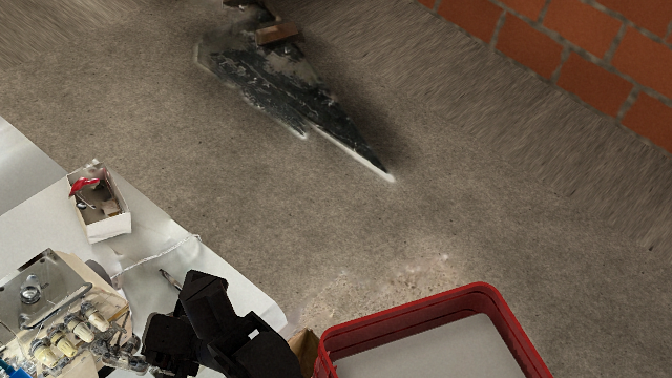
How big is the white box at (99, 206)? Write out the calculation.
True span ~ 14.6 cm
Edge pixels: (83, 169), (114, 238)
Apparent span = sqrt((114 - 83)**2 + (238 - 169)**2) = 76 px
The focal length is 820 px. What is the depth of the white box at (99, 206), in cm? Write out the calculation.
Distance from the camera = focal length * true span / apparent span = 820 * 14.6 / 76 = 157.5 cm
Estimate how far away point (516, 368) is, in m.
1.403
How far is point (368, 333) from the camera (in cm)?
143.6
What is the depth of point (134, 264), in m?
1.419
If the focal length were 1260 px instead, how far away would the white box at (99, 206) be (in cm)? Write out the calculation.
Distance from the camera = focal length * true span / apparent span = 1260 * 14.6 / 76 = 242.1 cm
